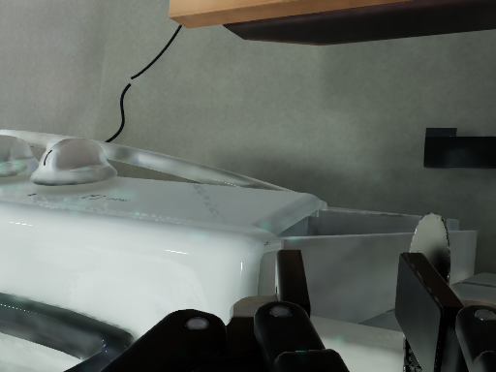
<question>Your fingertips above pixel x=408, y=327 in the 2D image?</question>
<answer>yes</answer>
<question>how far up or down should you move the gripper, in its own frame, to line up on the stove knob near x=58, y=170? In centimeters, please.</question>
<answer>down: 1.2 centimetres</answer>
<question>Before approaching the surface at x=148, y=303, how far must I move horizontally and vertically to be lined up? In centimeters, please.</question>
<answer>left: 7.6 centimetres; down: 4.5 centimetres</answer>
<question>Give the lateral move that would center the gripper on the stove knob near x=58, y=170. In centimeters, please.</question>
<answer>left: 15.1 centimetres</answer>
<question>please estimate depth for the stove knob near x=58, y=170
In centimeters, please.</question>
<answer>about 34.7 centimetres</answer>
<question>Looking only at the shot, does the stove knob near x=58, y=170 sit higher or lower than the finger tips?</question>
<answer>higher</answer>
